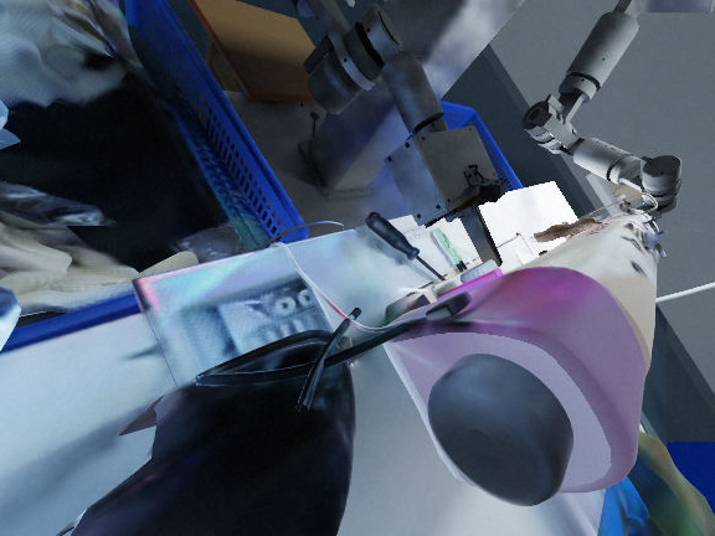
How much farther from the viewer is the blue plastic basket @ 247,145 than the dark grey disc @ 482,441? A rough figure will do. Write numbers in words. Thirty-nine centimetres
Work out how far the crumpled translucent bag @ 20,204 is from the camera's viewpoint. A rough figure will do. Write numbers in words. Forty-four centimetres
Say how far the spot at pixel 443,436 is from the screwdriver @ 389,230. A rough figure will do. Write numbers in words. Twenty-seven centimetres
Note to self: check how much farther the screwdriver @ 389,230 is from the camera than the spot at pixel 183,479. A rough figure will do. Write numbers in words. Twenty-three centimetres
What's the camera's distance to the spot at pixel 116,233? A rough figure will do. Write numbers in words. Fifty centimetres
Please identify which of the spot at pixel 443,436 and the spot at pixel 154,111 is nearest the camera. The spot at pixel 443,436
What distance is the spot at pixel 91,106 from the camera at? A rough figure will do. Write numbers in words. Fifty-two centimetres
